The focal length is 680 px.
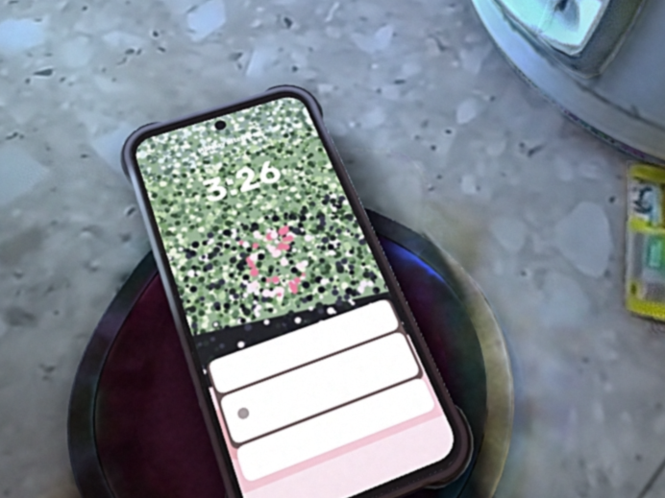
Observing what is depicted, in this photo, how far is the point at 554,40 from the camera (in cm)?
25.2

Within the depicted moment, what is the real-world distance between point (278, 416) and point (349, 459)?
2.7 cm

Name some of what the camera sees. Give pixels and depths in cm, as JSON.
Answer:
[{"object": "smartphone", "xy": [286, 431], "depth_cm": 22.7}]

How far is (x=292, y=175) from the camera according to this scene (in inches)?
10.61

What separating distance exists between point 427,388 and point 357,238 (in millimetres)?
61

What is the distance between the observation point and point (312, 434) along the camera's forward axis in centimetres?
22.7

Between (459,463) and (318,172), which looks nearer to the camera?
(459,463)

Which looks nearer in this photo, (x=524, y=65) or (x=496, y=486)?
(x=496, y=486)

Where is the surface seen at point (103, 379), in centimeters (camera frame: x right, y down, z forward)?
(-8.2, 4.7, 24.3)

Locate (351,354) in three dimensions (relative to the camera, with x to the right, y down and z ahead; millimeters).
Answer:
(7, 37, 239)

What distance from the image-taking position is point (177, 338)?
0.250m

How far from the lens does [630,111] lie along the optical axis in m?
0.260

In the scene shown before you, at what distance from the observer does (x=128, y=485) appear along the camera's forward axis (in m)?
0.227

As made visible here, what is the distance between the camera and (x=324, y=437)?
0.227m

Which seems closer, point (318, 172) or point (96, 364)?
point (96, 364)

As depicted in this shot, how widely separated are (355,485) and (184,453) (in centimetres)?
5.9

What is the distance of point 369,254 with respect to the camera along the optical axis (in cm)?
25.6
